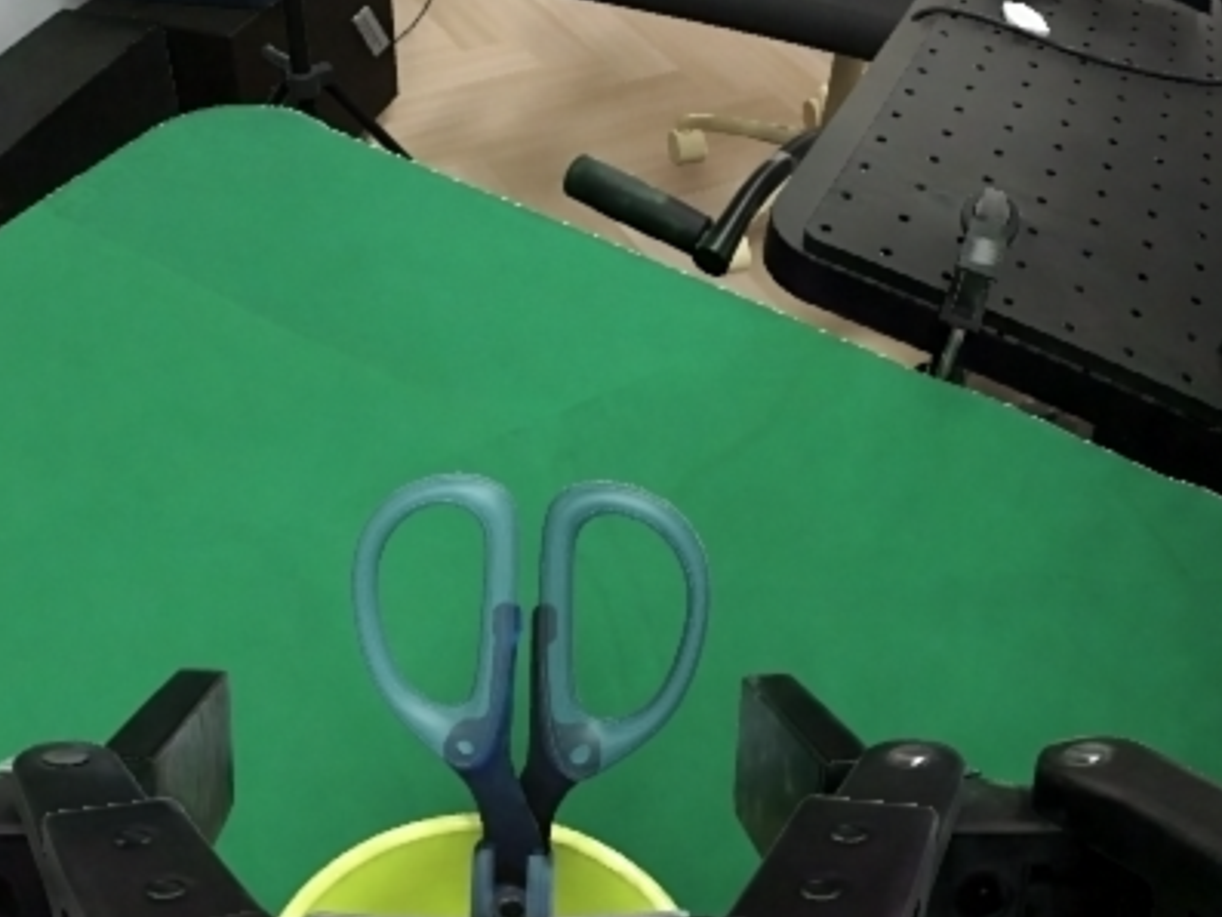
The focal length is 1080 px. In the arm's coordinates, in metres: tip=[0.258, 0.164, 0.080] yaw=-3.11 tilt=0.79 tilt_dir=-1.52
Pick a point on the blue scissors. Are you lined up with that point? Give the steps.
Blue scissors: at (561, 724)
Spot straight below the gripper: (486, 852)
Offset right in the picture ≈ 0.014 m
Offset up in the picture ≈ 0.016 m
Picture right, in the arm's axes = (cos(yaw), sin(yaw)) = (cos(-3.11), sin(-3.11)) = (-1.000, -0.032)
Picture up, in the arm's axes = (-sin(yaw), cos(yaw)) = (0.032, -1.000)
Move = offset right × picture right + offset up × picture up = 0.014 × (-1.000, -0.032) + 0.016 × (0.032, -1.000) = (-0.013, -0.016) m
Target = tip + move = (0.258, 0.164) + (-0.013, -0.016) = (0.245, 0.148) m
Distance to move = √((-0.013)² + (-0.016)²) = 0.021 m
Lined up (within 0.02 m)? 0.021 ≥ 0.02, so no
